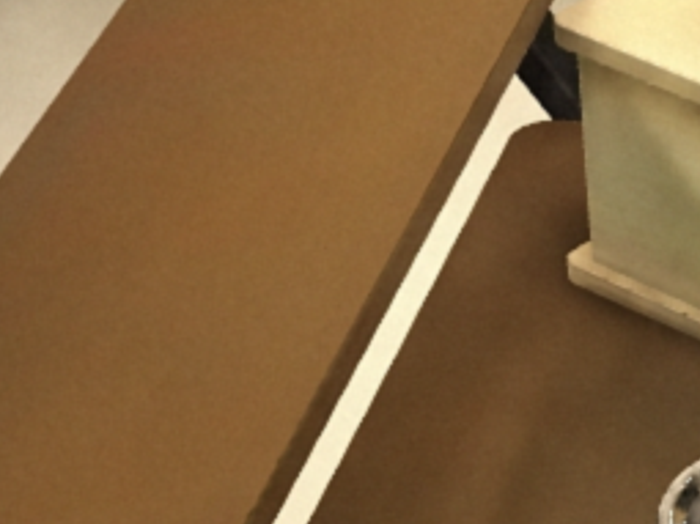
the spot at (x=220, y=385) depth value (metres) ... 1.33
the spot at (x=133, y=100) depth from viewpoint (metres) ... 1.49
the spot at (x=34, y=179) camera depth (metres) ... 1.45
camera-to-spot at (x=64, y=297) distance (metres) ... 1.38
depth of the spot at (x=119, y=89) (metres) ... 1.50
the spot at (x=462, y=12) camera range (metres) ... 1.53
the spot at (x=207, y=267) observed depth (metres) ... 1.39
